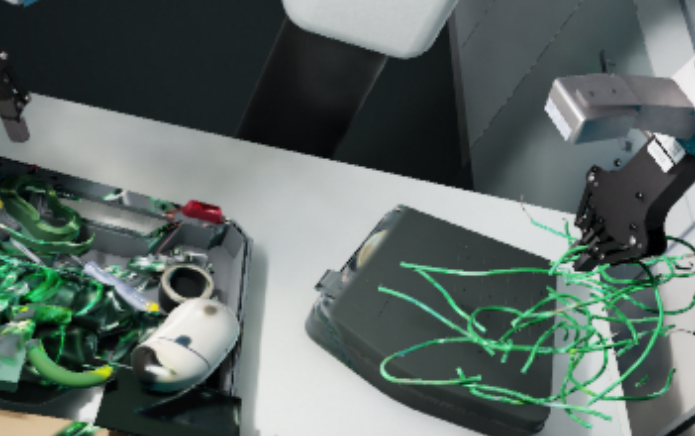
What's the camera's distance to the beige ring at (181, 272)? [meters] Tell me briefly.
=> That's 1.07 metres.
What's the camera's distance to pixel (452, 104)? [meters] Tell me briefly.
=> That's 2.57 metres.
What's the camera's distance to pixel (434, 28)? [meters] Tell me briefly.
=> That's 1.20 metres.
